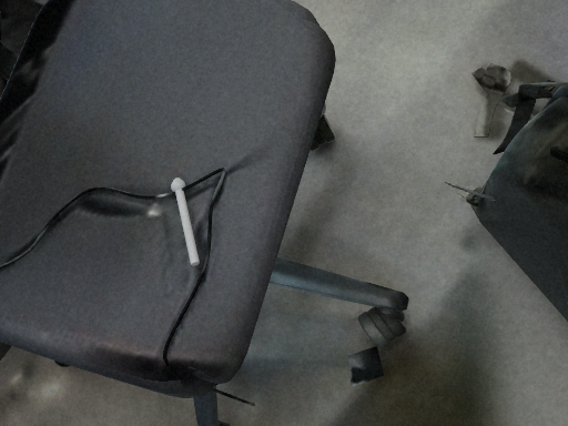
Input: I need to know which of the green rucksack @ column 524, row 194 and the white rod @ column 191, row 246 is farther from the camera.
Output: the green rucksack
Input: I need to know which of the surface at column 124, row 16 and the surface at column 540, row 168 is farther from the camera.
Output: the surface at column 124, row 16
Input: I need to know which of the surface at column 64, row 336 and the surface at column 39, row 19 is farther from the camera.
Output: the surface at column 39, row 19
